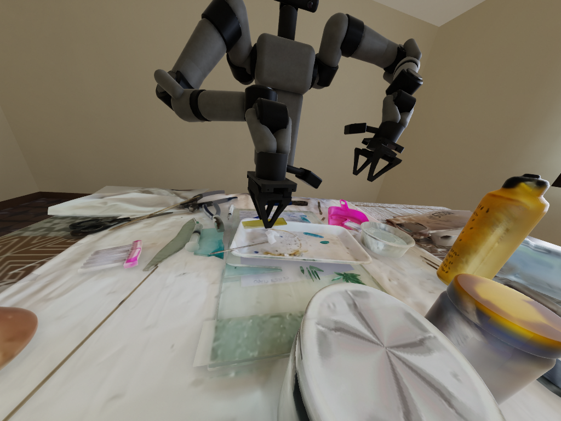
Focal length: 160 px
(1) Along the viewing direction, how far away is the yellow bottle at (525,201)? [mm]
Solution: 230 millimeters
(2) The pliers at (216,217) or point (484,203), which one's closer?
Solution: Point (484,203)
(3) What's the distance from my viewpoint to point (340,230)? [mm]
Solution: 431 millimeters
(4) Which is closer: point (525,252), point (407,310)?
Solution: Point (407,310)
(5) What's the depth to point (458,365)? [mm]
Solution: 90 millimeters
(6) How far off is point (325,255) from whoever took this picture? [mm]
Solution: 335 millimeters
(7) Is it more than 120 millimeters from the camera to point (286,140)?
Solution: Yep
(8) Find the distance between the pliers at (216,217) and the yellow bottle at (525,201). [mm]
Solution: 544 millimeters
